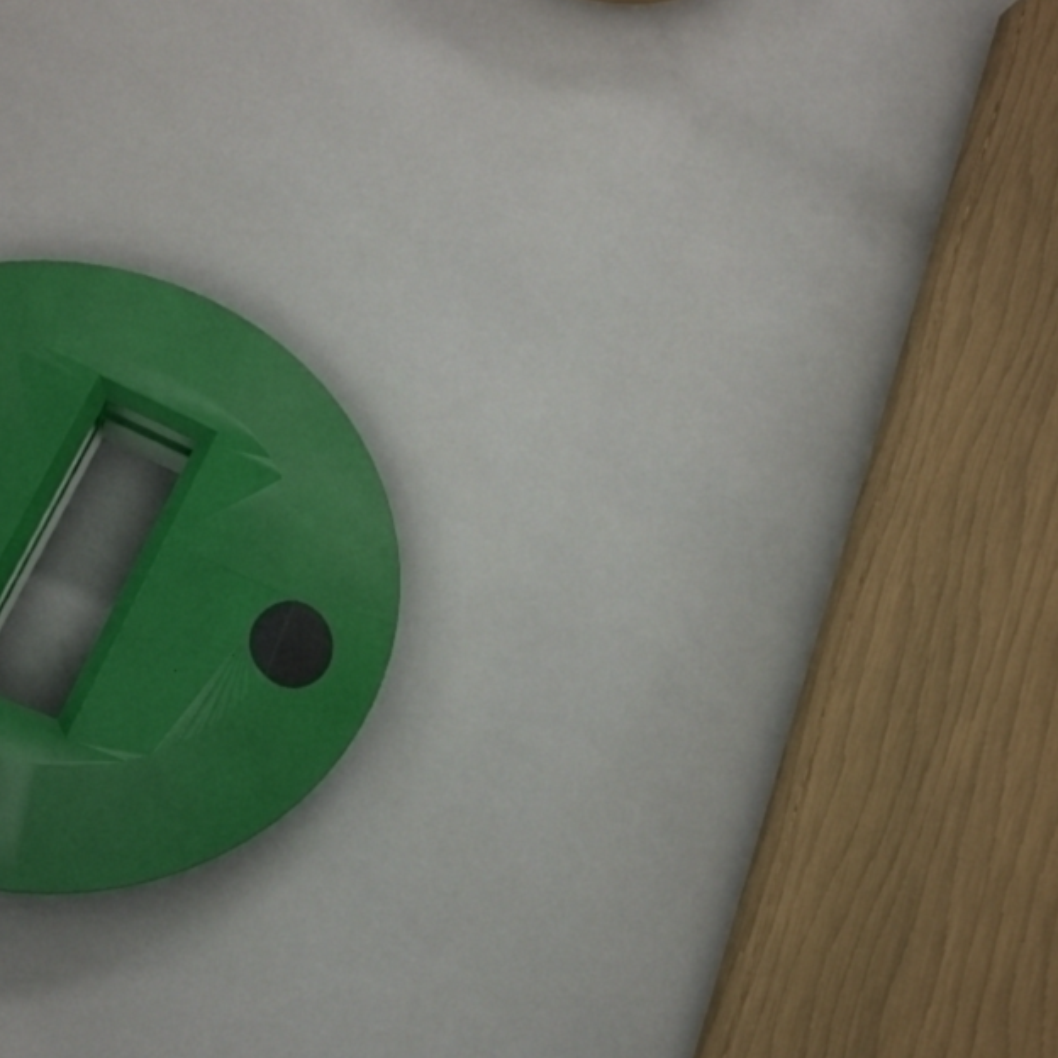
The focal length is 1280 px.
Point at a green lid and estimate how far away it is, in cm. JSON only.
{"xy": [158, 721], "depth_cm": 12.5}
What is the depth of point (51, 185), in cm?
14.6
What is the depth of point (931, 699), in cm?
14.5
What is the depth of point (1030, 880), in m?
0.12
